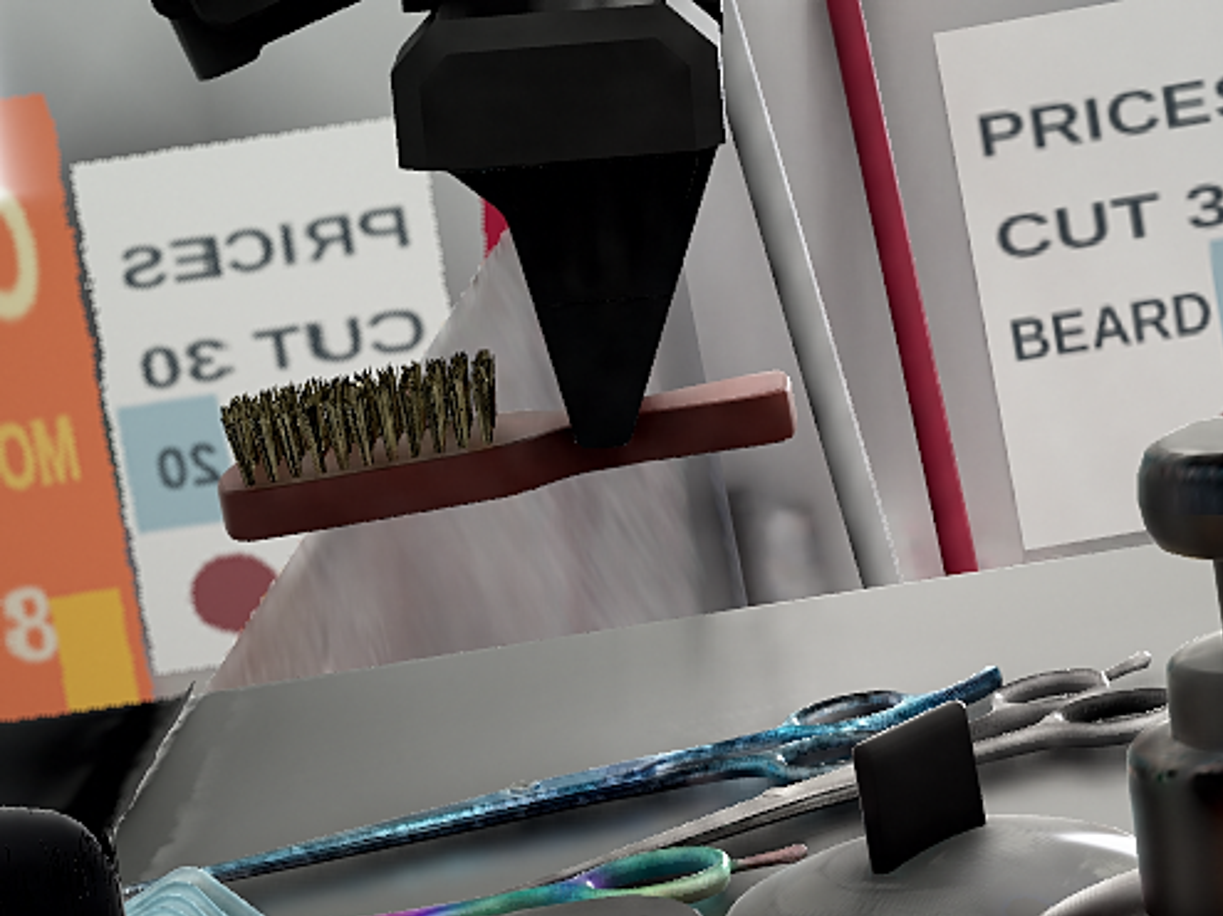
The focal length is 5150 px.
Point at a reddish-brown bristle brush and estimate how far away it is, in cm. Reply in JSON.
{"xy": [342, 464], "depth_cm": 105.8}
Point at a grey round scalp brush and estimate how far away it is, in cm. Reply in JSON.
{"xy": [966, 867], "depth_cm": 90.2}
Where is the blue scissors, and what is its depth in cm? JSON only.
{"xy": [620, 781], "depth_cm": 107.3}
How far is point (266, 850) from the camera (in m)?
1.09
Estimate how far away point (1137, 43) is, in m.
2.67
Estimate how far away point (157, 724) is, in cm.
118.8
